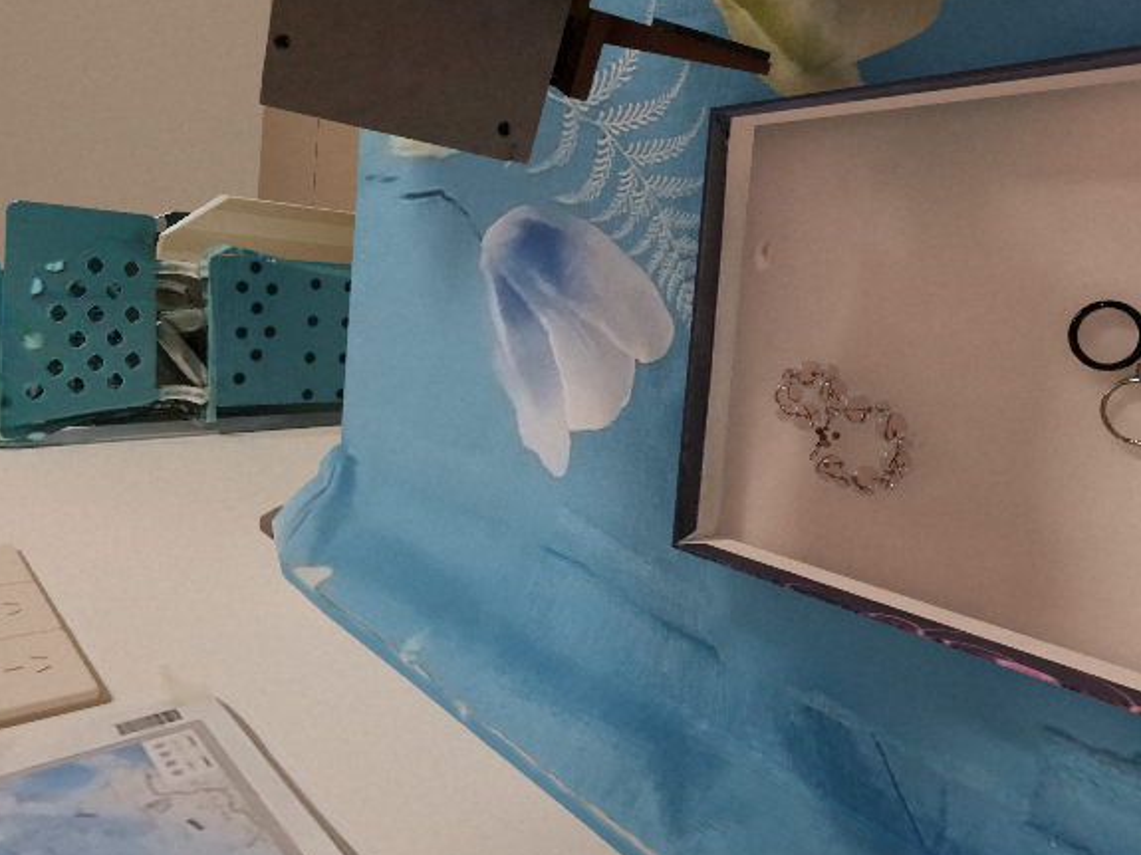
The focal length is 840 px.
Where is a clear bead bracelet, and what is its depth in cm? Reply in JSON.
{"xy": [899, 451], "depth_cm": 30.5}
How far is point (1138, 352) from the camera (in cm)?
25.8
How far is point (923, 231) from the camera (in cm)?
31.5
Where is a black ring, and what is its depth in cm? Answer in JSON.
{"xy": [1114, 367], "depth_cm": 26.3}
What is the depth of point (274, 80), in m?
0.243
